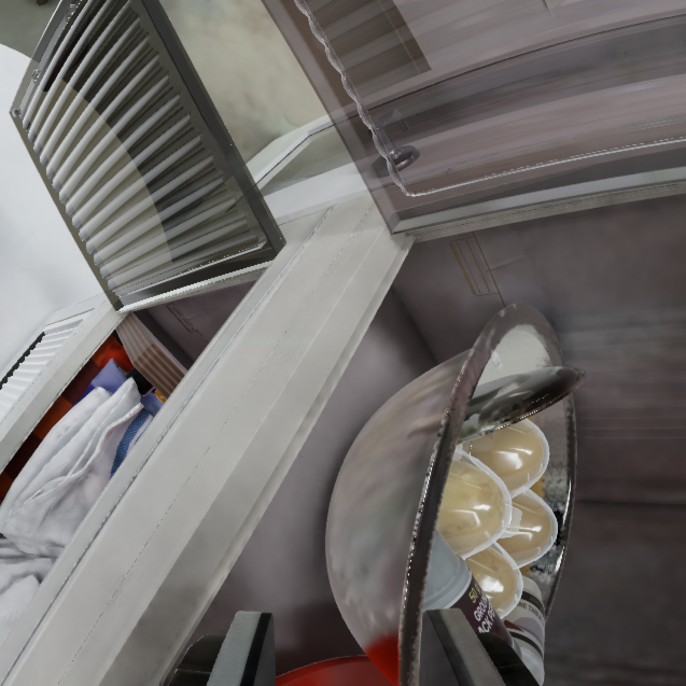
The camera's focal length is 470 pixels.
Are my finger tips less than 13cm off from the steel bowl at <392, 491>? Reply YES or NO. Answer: YES
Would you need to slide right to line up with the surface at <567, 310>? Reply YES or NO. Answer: YES
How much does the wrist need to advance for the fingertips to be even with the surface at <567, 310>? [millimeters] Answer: 125mm
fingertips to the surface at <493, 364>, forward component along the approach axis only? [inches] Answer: 6in
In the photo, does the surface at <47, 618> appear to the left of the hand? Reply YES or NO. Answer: YES
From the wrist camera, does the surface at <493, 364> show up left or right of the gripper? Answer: Right
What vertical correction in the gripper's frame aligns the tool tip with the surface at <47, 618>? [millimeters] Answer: 20mm down
